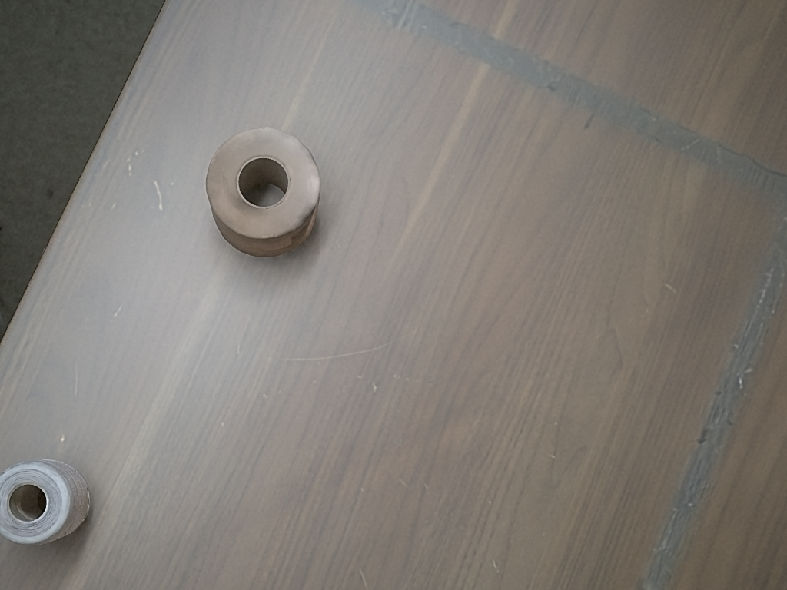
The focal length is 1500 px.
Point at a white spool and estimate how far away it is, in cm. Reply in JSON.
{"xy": [68, 492], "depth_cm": 89.1}
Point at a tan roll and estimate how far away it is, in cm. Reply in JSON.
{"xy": [280, 153], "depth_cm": 93.8}
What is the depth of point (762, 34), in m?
1.059
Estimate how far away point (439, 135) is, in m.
1.034
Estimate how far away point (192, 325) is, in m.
1.007
